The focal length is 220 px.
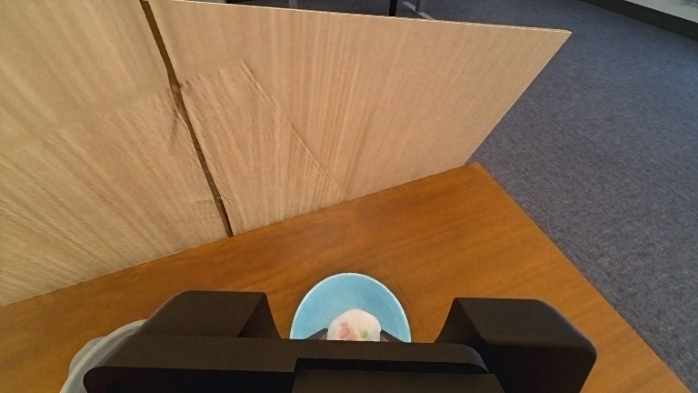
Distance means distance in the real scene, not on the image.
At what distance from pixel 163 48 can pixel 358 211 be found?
0.175 metres

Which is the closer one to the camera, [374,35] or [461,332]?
[461,332]

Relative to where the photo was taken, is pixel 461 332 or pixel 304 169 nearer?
pixel 461 332

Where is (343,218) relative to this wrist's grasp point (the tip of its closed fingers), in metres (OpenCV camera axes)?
(-0.008, -0.065, 0.079)

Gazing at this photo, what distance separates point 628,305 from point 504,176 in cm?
63.3

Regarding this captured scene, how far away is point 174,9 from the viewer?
8.5 centimetres

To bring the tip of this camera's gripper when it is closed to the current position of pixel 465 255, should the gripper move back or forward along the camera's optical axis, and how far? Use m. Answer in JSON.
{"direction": "forward", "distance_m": 0.056}

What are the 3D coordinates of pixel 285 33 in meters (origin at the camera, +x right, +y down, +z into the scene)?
(-0.029, -0.075, 0.103)

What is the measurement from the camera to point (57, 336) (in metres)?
0.168

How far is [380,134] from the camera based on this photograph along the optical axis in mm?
175

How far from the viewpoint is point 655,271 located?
874mm

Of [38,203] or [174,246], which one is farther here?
[174,246]

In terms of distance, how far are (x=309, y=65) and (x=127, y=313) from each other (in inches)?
9.00

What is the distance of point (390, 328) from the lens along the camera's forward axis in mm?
161

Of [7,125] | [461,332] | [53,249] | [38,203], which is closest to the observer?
[461,332]

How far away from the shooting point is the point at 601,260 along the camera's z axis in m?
0.901

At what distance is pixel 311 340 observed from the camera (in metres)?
0.036

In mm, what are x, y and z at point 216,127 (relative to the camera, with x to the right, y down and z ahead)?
(-75, -39, 126)

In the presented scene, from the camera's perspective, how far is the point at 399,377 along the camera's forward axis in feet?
0.105

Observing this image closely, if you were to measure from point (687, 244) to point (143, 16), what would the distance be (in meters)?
1.734

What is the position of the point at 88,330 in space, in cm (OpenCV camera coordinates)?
(-19.7, 10.1, 16.9)

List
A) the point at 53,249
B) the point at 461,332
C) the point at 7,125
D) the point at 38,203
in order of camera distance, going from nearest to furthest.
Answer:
the point at 461,332
the point at 7,125
the point at 38,203
the point at 53,249

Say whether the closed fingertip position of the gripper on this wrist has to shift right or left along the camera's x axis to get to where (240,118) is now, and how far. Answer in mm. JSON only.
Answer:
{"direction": "left", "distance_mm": 63}

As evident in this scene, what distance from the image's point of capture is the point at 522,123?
4.535 feet

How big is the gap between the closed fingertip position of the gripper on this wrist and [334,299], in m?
0.036

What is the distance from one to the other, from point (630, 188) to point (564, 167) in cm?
27.9
